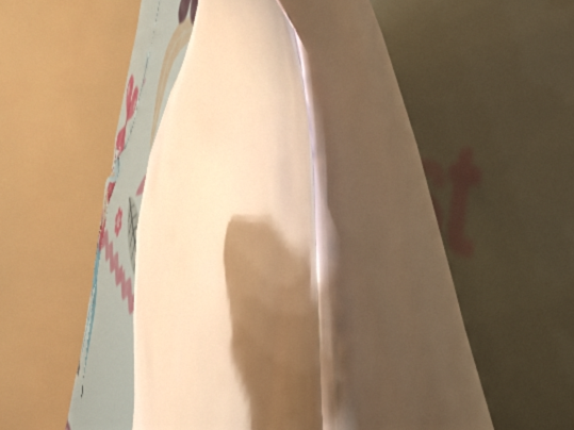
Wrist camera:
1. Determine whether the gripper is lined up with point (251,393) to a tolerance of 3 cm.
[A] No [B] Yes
B
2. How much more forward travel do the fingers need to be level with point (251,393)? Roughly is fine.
1 cm
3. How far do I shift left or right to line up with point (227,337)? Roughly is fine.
1 cm left
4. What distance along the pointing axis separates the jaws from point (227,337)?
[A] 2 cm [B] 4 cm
A
